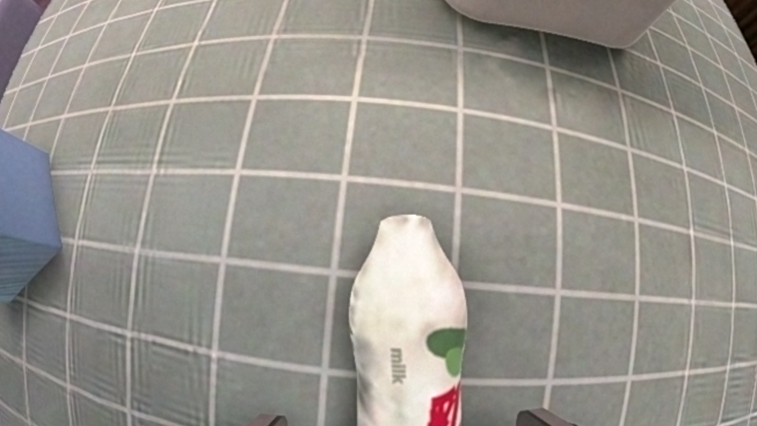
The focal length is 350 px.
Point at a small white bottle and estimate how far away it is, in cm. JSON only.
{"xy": [428, 331], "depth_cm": 9.6}
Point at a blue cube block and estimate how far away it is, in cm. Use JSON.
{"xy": [2, 193], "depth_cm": 9.9}
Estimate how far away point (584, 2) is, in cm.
11.8
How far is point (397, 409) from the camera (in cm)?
9.5
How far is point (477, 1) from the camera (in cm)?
13.3
